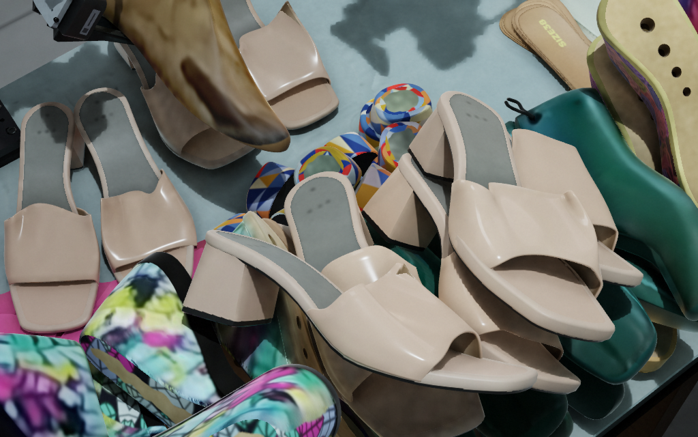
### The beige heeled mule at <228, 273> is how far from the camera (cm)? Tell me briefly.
Approximately 64.3 cm.

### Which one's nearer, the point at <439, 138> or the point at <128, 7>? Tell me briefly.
Closer: the point at <439, 138>

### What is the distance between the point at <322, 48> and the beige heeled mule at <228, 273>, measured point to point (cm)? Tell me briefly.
~51.8 cm

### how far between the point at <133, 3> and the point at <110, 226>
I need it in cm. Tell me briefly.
About 21.5 cm apart.

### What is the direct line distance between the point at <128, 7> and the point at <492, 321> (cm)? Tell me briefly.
About 47.0 cm.

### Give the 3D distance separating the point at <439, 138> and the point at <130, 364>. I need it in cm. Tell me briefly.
I'd say 28.4 cm.

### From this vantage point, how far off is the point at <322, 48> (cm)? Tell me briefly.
Approximately 110.6 cm.

